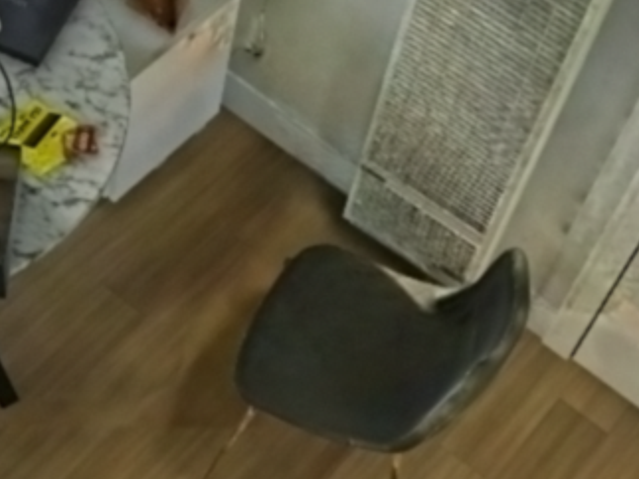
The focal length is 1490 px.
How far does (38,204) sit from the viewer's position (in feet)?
9.536

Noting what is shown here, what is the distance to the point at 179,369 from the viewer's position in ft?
11.738

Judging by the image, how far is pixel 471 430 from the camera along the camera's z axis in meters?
3.611

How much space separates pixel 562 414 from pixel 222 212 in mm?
1006

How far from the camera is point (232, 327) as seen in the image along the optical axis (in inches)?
144.38

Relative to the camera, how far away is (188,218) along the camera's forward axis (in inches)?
150.73

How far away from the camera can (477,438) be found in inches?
141.79

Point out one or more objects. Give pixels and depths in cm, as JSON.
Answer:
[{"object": "chair", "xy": [408, 357], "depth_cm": 316.7}]

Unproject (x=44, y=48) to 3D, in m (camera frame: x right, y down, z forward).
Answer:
(-0.557, -0.384, 3.083)

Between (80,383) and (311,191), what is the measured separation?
32.77 inches

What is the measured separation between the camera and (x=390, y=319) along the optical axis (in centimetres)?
320.5

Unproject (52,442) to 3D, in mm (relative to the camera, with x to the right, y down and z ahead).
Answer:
(-613, 466, 3417)

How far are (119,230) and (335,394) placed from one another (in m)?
0.946

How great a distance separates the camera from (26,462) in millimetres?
3379

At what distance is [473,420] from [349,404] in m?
0.654
